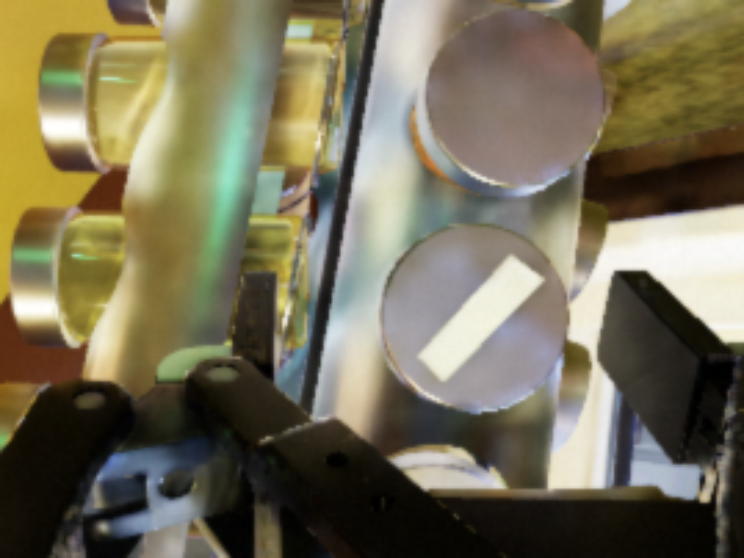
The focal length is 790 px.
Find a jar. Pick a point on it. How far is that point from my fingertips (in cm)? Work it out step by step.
Where the fingertips would meet: pixel (431, 298), depth ≈ 17.0 cm
Jar: pixel (81, 269), depth ≈ 22.6 cm
Ahead = object depth - fingertip depth = 22.6 - 17.0 = 5.6 cm
Right of the fingertips ≈ -9.0 cm
Down from the fingertips ≈ -0.8 cm
Distance = √(ahead² + right² + down²) = √(5.6² + (-9.0)² + (-0.8)²) = 10.6 cm
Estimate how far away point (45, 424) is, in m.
0.104
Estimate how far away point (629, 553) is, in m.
0.087
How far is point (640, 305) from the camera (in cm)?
14.7
